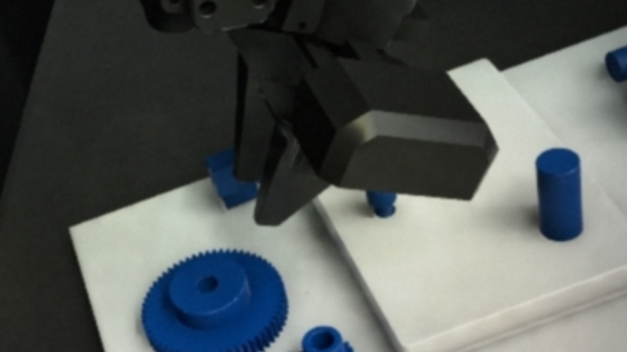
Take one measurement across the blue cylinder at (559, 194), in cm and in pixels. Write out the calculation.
Real size ≈ 1.6 cm
Edges: (537, 195), (580, 194)
Size in pixels = √((580 - 537)² + (195 - 194)²) = 43 px
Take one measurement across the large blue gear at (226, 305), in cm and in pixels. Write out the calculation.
Real size ≈ 6.2 cm
Edges: (148, 337), (284, 283)
Size in pixels = √((284 - 148)² + (337 - 283)²) = 146 px
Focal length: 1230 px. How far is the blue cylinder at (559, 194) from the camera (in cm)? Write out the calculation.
Depth = focal length × real size / size in pixels = 1230 × 1.6 / 43 = 45.8 cm
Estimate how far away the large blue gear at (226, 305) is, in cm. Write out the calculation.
Depth = focal length × real size / size in pixels = 1230 × 6.2 / 146 = 52.2 cm
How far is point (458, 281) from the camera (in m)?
0.492
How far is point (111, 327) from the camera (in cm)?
54.2
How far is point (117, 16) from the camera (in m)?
0.741
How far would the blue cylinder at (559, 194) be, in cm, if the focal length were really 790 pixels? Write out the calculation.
Depth = focal length × real size / size in pixels = 790 × 1.6 / 43 = 29.4 cm
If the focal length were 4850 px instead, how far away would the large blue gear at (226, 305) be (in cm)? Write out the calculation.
Depth = focal length × real size / size in pixels = 4850 × 6.2 / 146 = 206.0 cm
